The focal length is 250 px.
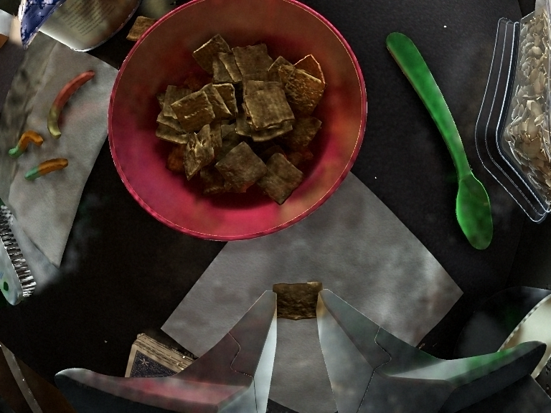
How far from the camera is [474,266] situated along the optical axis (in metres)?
0.150

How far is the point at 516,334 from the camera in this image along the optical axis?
135mm

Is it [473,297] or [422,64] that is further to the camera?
[473,297]

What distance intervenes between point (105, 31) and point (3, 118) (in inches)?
6.24

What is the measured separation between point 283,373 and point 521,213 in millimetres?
238

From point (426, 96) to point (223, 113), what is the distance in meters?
0.124

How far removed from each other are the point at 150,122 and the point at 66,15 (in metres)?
0.102

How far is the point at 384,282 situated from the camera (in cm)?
15.0

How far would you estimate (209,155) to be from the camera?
0.121 meters

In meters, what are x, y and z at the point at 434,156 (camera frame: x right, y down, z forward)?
(0.104, -0.033, 0.141)

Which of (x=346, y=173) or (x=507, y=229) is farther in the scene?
(x=507, y=229)

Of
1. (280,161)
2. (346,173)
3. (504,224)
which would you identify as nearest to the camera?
(346,173)

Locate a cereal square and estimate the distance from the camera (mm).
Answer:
[295,297], 91 mm

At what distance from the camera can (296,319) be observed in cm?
9.7

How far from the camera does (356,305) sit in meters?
0.152

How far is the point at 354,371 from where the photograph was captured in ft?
0.174

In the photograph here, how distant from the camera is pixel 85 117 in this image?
139mm

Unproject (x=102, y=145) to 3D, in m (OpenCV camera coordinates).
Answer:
(-0.119, -0.042, 0.143)

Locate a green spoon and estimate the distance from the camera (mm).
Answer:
[471, 216], 142 mm
